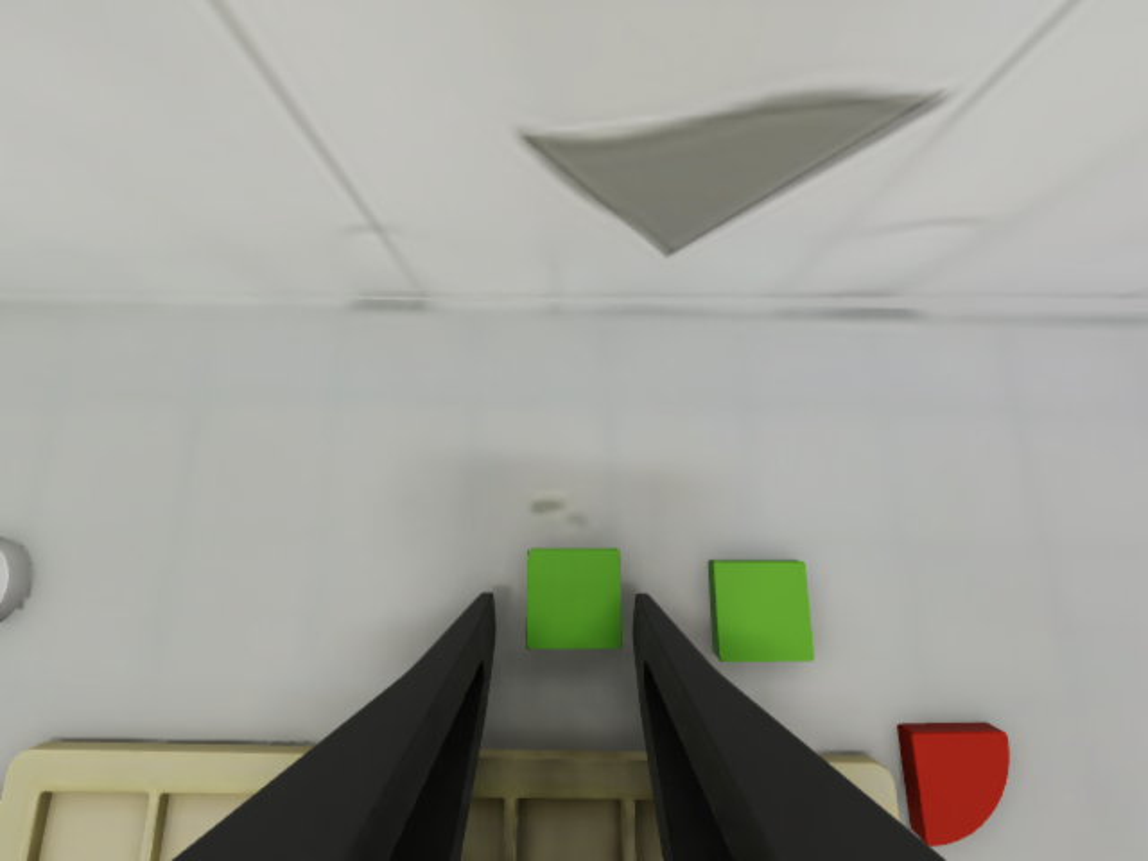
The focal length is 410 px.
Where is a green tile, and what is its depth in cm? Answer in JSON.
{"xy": [571, 616], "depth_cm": 10.6}
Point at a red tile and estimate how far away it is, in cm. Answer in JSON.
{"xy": [946, 811], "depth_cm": 9.9}
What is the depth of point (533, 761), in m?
0.100
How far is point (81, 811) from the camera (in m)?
0.099
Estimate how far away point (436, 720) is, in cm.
6.1
